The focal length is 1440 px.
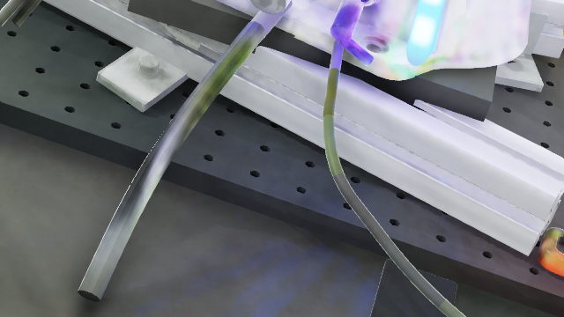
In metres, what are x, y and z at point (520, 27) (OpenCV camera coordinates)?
(0.131, -0.072, 0.790)

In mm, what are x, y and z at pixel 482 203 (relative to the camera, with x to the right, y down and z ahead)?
(103, 23, 740)

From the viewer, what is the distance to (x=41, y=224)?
0.684 metres

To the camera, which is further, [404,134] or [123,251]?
[404,134]

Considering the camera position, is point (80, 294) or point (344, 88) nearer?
point (80, 294)

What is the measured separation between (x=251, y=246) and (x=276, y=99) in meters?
0.094

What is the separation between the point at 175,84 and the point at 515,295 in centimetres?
21.4

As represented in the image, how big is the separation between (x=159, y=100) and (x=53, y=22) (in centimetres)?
8.5

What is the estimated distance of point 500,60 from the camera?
0.784m

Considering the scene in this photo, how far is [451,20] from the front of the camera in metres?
0.749

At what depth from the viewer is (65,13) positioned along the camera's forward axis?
820 mm

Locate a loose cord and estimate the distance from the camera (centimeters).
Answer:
(184,122), 68.1 centimeters

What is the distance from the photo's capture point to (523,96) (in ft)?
2.909

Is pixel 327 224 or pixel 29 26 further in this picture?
pixel 29 26

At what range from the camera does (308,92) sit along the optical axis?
758 mm

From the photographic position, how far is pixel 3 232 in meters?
0.673

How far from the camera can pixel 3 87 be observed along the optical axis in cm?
74.4

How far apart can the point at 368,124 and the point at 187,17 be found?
112mm
